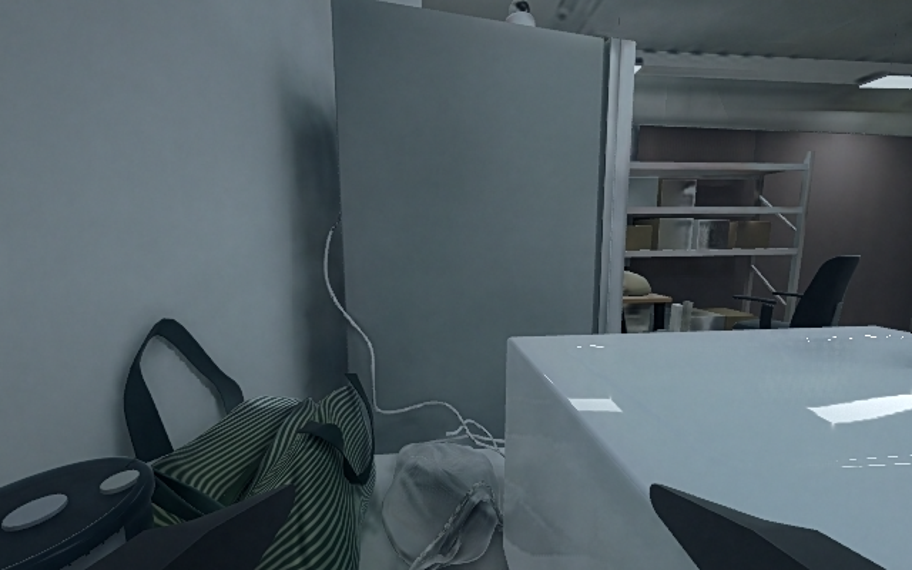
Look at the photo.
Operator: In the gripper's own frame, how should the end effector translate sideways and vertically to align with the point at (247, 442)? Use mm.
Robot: It's 224 mm left and 82 mm down.
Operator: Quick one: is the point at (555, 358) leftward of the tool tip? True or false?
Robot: false
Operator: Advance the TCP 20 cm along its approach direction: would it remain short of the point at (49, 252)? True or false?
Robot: false
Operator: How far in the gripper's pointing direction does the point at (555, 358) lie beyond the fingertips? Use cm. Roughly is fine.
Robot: 18 cm more.
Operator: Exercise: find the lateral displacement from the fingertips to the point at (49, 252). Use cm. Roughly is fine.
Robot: Probably 29 cm left.
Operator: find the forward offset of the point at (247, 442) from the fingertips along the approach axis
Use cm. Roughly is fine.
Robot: 25 cm or so.
